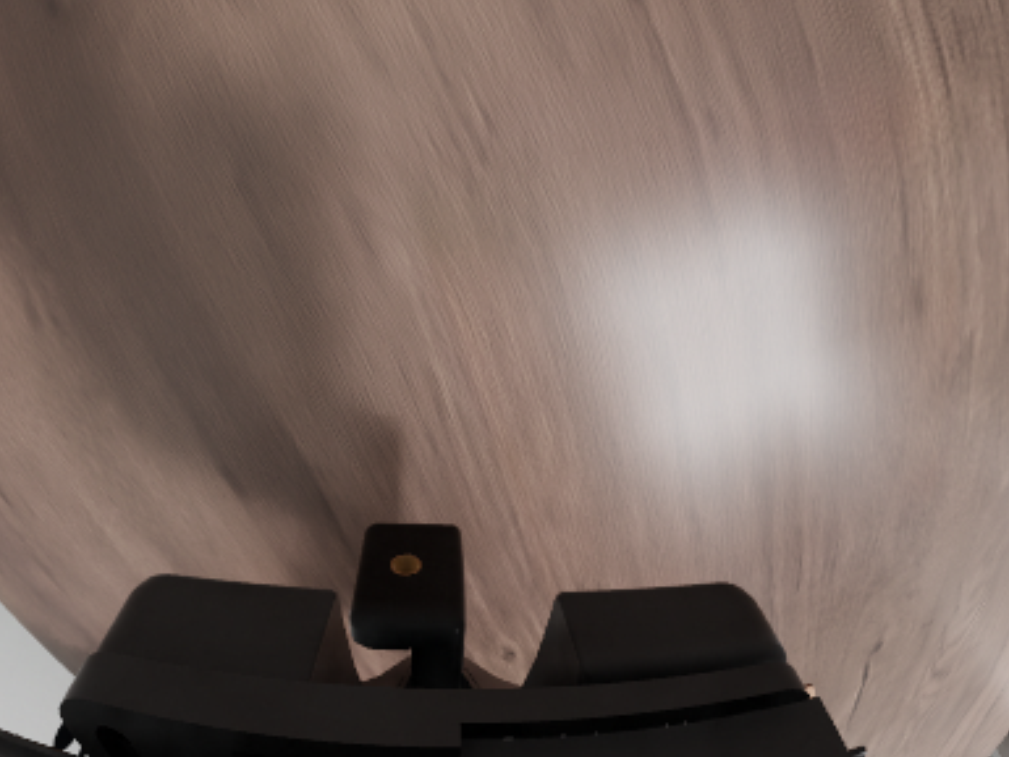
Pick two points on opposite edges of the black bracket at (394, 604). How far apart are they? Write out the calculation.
Actual size ~ 2.4 cm
Edges: (351, 603), (466, 607)
Size in the image = sqrt((466 - 351)**2 + (607 - 603)**2) = 115 px
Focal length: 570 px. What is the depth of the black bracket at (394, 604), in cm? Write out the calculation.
Distance = focal length * actual size / size in the image = 570 * 2.4 / 115 = 11.9 cm
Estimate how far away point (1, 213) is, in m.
0.129
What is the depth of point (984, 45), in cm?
9.2
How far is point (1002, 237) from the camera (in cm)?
12.0
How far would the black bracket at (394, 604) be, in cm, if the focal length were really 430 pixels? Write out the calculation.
Distance = focal length * actual size / size in the image = 430 * 2.4 / 115 = 9.0 cm
